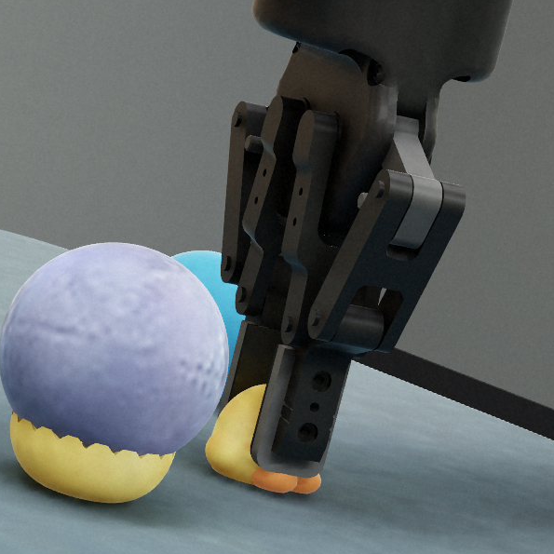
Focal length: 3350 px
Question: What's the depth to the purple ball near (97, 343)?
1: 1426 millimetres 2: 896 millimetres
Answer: 2

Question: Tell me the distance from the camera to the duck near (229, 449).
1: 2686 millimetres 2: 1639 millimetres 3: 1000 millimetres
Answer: 3

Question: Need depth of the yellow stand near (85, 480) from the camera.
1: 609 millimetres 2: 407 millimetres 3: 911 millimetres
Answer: 3

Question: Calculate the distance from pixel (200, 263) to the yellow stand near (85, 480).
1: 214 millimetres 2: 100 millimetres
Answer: 1

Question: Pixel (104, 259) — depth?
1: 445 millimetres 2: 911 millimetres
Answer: 2

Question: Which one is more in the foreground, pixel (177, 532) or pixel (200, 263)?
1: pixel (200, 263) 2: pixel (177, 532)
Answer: 2

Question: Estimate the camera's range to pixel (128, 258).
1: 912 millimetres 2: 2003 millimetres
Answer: 1

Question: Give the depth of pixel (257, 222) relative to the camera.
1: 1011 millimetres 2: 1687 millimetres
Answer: 1

